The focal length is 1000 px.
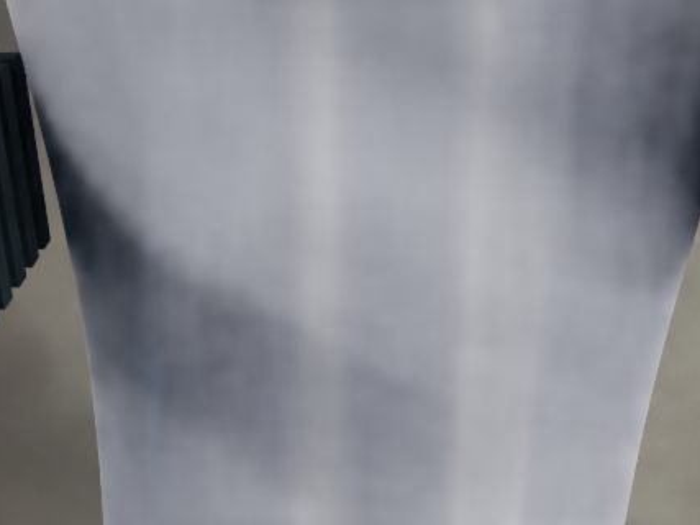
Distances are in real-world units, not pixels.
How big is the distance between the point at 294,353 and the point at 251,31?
0.024m

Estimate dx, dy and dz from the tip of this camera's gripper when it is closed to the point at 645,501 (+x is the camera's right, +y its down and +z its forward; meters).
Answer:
(0.075, 0.077, 0.158)

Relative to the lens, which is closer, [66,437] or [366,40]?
[366,40]

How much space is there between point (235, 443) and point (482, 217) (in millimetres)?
26

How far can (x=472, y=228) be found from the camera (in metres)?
0.072

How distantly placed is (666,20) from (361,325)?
3.1 cm

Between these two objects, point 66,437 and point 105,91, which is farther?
point 66,437

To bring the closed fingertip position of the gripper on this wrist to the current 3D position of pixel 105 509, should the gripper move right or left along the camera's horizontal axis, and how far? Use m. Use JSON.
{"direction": "left", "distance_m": 0.024}

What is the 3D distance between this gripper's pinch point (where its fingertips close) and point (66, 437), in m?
0.142

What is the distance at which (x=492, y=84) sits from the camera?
0.227ft

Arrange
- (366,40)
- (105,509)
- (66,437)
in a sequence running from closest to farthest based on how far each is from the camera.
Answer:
1. (366,40)
2. (105,509)
3. (66,437)

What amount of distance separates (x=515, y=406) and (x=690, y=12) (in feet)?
0.103

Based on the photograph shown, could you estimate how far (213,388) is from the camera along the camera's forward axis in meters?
0.078

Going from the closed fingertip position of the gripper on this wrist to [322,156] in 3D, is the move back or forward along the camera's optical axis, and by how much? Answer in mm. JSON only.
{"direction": "back", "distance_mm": 32}

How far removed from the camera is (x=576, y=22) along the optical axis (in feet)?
0.225

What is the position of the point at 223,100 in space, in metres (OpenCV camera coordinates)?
(-0.009, -0.012, 0.072)

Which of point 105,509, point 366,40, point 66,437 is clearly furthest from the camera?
point 66,437

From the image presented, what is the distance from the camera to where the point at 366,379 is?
75 mm

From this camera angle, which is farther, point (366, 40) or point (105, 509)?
point (105, 509)

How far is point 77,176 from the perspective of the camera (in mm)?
83

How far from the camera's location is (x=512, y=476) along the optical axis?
0.077 m

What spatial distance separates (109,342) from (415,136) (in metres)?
0.033

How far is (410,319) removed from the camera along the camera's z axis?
0.242 ft

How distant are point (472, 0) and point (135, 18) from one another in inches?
0.96

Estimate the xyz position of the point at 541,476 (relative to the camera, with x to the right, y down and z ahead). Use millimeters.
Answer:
(15, 17, 78)

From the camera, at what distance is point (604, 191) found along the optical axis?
0.243 ft

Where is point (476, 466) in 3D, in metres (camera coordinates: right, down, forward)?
(0.010, 0.015, 0.076)
